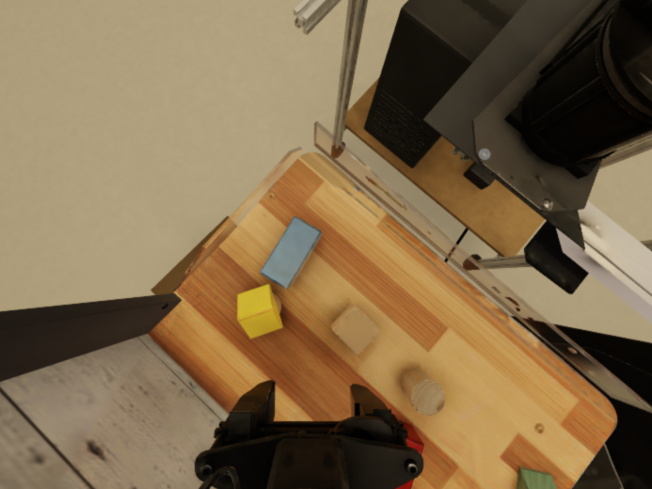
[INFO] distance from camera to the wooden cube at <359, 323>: 22.6 cm
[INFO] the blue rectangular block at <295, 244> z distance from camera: 23.2 cm
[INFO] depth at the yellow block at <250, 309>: 20.7 cm
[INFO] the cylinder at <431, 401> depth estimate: 21.9 cm
